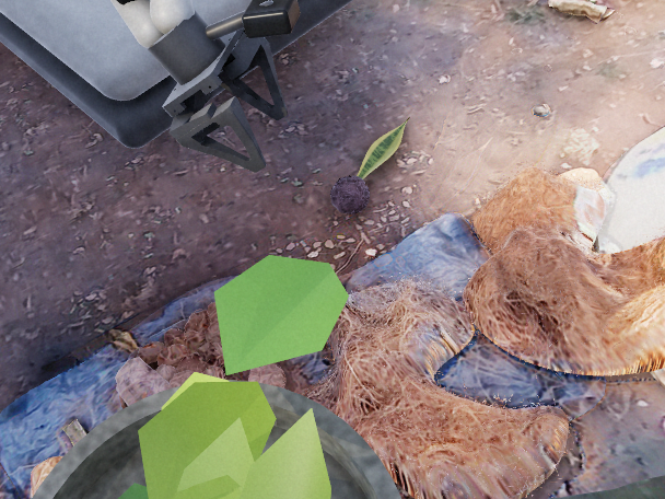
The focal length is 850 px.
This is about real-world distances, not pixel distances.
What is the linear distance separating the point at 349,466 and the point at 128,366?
0.561 m

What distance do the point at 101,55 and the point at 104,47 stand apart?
0.035 feet

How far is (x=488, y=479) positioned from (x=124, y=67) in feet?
2.085

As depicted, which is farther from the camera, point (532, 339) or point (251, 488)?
point (532, 339)

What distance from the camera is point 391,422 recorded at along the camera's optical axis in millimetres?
867

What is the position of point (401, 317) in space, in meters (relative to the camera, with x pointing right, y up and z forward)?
(0.073, -0.071, 0.924)

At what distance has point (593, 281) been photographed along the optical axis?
91.6cm

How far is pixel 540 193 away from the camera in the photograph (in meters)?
0.977

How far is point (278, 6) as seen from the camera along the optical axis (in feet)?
2.344

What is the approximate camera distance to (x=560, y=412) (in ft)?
2.893

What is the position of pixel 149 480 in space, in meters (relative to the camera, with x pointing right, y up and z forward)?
(-0.067, -0.084, 0.320)

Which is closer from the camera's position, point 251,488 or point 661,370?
point 251,488

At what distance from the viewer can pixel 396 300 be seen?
95.0cm

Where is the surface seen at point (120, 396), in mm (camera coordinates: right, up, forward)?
(-228, -156, 932)

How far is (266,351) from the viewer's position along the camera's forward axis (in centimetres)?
34.6

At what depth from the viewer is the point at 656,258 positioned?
3.027ft

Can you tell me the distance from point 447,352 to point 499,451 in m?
0.133

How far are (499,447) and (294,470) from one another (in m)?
0.562

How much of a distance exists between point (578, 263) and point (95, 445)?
2.015 feet

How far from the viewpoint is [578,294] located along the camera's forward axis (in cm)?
89.3
